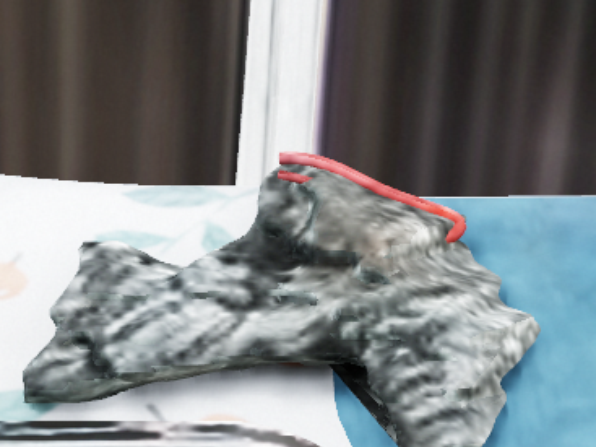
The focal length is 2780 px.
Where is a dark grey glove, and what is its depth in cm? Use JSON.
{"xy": [434, 327], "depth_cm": 83.5}
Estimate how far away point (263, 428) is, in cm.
79.8
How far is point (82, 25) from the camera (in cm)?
115.7
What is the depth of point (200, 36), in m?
1.19
